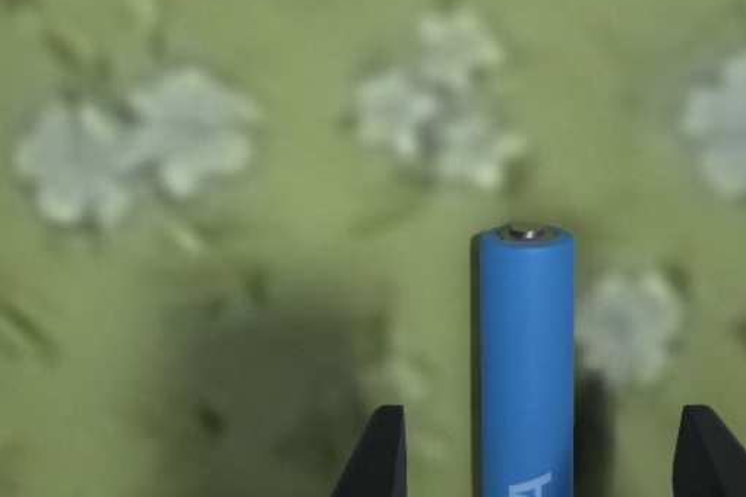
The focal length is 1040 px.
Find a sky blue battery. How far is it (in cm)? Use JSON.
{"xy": [539, 326], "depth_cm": 14.7}
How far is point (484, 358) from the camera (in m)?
0.15
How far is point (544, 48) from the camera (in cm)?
15.4
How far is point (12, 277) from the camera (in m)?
0.16
